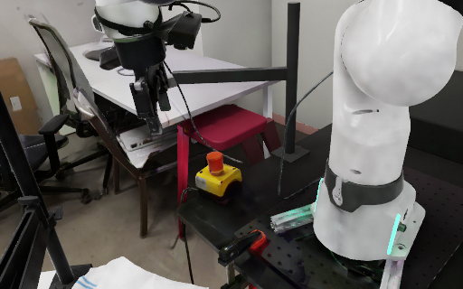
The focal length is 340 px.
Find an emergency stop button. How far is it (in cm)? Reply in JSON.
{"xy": [222, 179], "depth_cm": 74.3}
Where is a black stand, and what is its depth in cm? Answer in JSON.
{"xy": [26, 262], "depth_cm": 53.8}
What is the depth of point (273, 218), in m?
0.659
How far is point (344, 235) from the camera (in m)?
0.559
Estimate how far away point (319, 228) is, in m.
0.605
